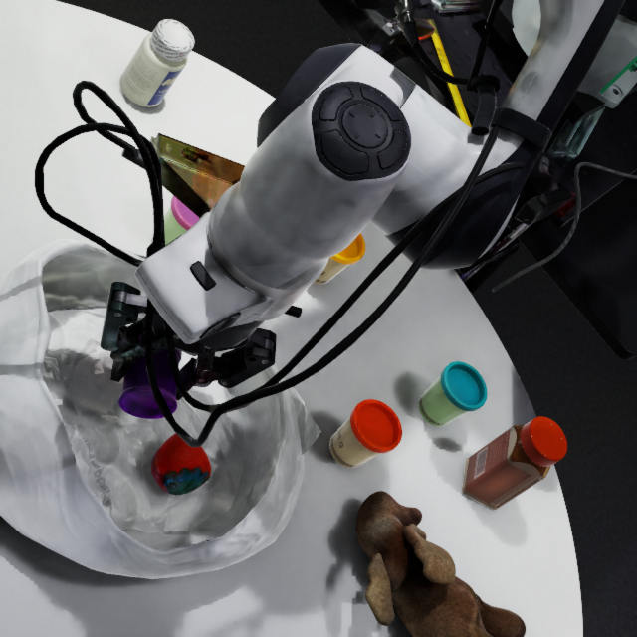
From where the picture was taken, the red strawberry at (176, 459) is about 1.071 m away.
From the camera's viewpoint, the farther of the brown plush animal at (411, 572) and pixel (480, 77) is the brown plush animal at (411, 572).
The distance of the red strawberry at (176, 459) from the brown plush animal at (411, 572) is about 0.226 m.
